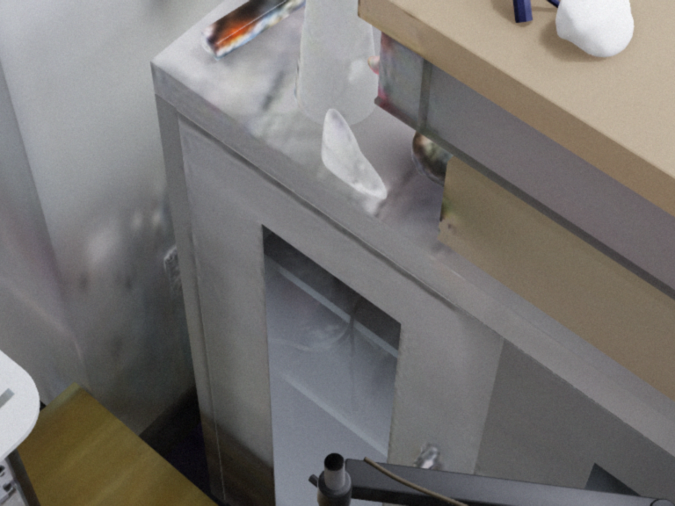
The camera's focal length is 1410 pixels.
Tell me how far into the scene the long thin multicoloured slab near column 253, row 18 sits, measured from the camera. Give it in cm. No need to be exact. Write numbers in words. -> One hundred forty-three centimetres.
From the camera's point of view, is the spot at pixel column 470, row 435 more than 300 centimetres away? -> No.
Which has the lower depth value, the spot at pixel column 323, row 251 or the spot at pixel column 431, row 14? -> The spot at pixel column 431, row 14.
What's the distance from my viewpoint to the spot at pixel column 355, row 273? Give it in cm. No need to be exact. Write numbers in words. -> One hundred forty-four centimetres.
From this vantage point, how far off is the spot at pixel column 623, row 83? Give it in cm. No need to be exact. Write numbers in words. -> One hundred seven centimetres.
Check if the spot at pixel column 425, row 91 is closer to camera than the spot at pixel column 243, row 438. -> Yes.
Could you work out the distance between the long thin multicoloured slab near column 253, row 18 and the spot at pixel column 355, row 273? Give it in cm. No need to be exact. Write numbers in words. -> Twenty-eight centimetres.
